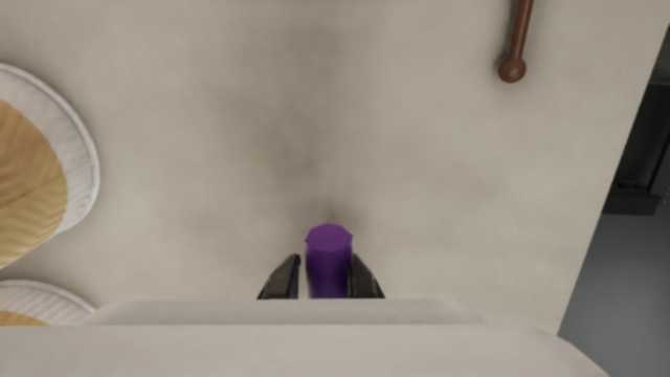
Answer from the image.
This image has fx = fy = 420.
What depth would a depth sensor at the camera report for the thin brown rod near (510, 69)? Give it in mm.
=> 133 mm.
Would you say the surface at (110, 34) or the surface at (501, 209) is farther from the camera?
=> The surface at (501, 209).
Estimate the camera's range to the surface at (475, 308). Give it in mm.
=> 185 mm.
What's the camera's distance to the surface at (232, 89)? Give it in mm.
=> 147 mm.
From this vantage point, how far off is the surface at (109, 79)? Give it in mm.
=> 147 mm.
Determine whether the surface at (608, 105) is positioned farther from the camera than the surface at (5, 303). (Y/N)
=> N.
